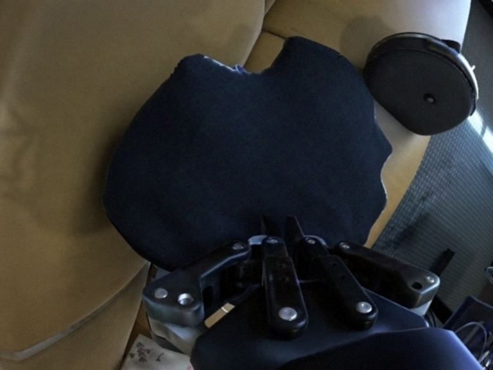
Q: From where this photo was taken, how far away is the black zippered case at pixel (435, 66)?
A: 0.275 m
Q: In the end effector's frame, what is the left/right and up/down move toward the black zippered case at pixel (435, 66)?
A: 0.281 m to the right, 0.183 m up
